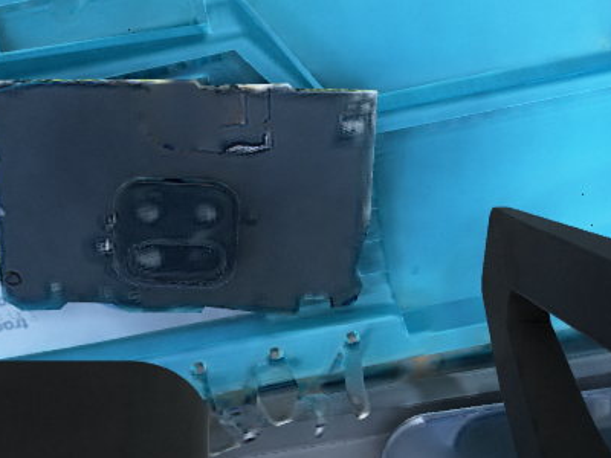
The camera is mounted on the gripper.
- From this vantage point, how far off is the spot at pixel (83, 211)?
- About 20.0 centimetres
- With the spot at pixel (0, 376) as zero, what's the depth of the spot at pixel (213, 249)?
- About 12.2 centimetres
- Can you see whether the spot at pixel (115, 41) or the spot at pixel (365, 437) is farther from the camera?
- The spot at pixel (365, 437)
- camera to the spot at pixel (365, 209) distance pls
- About 20.4 centimetres
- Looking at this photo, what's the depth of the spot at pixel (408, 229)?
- About 21.7 centimetres
